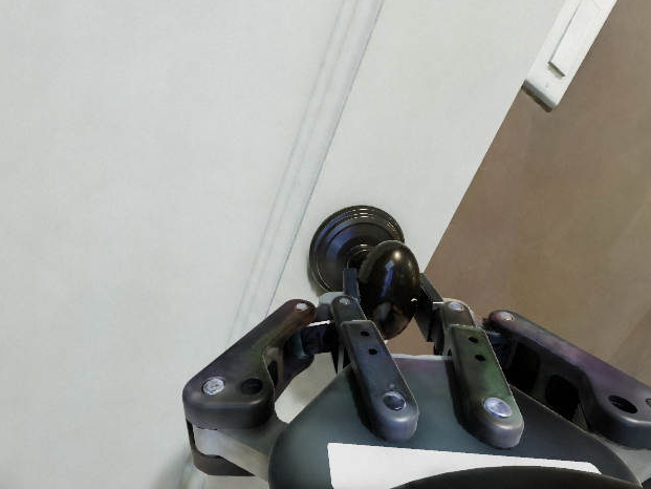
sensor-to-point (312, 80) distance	16.9 centimeters
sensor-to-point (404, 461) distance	6.2 centimeters
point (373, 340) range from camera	9.1 centimeters
